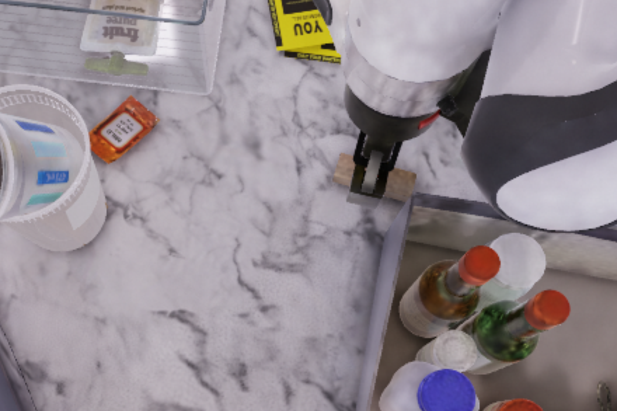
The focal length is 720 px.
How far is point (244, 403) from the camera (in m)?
0.652
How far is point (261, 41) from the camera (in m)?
0.736
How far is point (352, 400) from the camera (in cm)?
65.0
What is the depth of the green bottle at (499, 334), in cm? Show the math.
True size ≈ 4.9 cm
Edges: (488, 305), (511, 364)
Size in the image = √((511 - 488)² + (364 - 305)²) = 63 px
Depth = focal length × true size / size in the image = 720 × 4.9 / 63 = 56.0 cm
